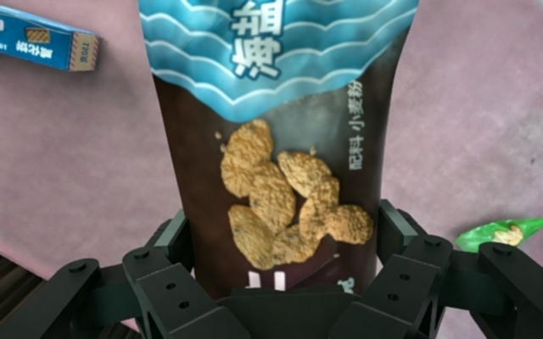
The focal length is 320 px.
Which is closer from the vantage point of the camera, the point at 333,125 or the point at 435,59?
the point at 333,125

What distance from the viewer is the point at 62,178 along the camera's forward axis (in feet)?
1.489

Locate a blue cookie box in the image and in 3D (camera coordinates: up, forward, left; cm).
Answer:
(41, 49), at (13.1, 35.0, 25.2)

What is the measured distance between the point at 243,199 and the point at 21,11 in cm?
44.4

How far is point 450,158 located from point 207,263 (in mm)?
414

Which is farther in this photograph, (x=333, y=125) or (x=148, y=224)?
(x=148, y=224)

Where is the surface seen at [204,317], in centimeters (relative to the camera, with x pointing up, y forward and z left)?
(-3.1, 6.8, 1.4)

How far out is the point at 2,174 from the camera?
0.452 metres

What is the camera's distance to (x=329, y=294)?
0.277 ft

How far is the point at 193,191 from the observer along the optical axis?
5.05 inches

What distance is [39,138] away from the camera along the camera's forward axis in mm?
437

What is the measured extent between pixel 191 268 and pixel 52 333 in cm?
6.1

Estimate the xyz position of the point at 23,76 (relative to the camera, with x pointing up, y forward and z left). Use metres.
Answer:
(0.120, 0.414, 0.321)

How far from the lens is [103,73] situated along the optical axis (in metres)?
0.412

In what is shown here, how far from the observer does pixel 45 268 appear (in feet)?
1.631

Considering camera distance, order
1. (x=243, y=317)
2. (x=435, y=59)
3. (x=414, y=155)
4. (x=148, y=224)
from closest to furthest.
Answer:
(x=243, y=317)
(x=435, y=59)
(x=414, y=155)
(x=148, y=224)

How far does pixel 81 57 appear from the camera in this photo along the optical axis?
0.375 m

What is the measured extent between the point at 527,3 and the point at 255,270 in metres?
0.473
